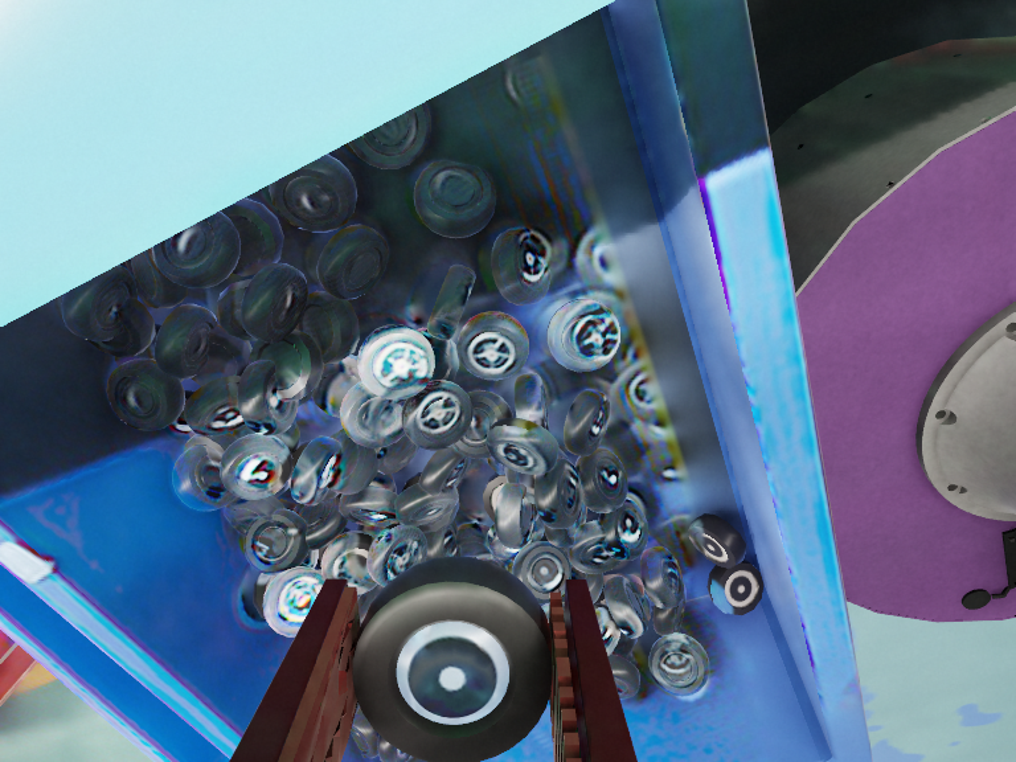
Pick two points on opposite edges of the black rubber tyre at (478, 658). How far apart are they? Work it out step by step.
Physical size ≈ 3.4 cm
Edge pixels: (353, 658), (551, 658)
Apparent size = 551 − 353 = 198 px
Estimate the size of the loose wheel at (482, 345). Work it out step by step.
Physical size ≈ 3.4 cm
Edge pixels: (457, 345), (528, 345)
Apparent size = 528 − 457 = 71 px
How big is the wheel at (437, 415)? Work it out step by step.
Physical size ≈ 3.4 cm
Edge pixels: (409, 439), (466, 392)
Apparent size = √((466 − 409)² + (439 − 392)²) = 74 px
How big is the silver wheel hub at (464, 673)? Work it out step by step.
Physical size ≈ 2.0 cm
Edge pixels: (396, 673), (509, 673)
Apparent size = 509 − 396 = 113 px
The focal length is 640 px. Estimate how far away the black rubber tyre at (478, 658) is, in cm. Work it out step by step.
Depth = focal length × physical size / apparent size = 640 × 3.4 / 198 = 11.0 cm
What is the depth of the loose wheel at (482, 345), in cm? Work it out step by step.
Depth = focal length × physical size / apparent size = 640 × 3.4 / 71 = 30.6 cm
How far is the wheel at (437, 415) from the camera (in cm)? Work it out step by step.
Depth = focal length × physical size / apparent size = 640 × 3.4 / 74 = 29.4 cm
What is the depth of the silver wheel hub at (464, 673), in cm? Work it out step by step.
Depth = focal length × physical size / apparent size = 640 × 2.0 / 113 = 11.3 cm
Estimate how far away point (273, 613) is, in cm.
32.2
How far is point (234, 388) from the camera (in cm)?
29.9
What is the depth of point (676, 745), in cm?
35.9
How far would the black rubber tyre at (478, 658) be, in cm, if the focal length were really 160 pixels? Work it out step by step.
Depth = focal length × physical size / apparent size = 160 × 3.4 / 198 = 2.7 cm
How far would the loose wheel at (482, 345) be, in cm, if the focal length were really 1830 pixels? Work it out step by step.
Depth = focal length × physical size / apparent size = 1830 × 3.4 / 71 = 87.6 cm
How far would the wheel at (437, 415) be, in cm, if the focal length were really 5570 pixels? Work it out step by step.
Depth = focal length × physical size / apparent size = 5570 × 3.4 / 74 = 255.9 cm
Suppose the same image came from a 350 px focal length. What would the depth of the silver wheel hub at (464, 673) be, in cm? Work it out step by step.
Depth = focal length × physical size / apparent size = 350 × 2.0 / 113 = 6.2 cm
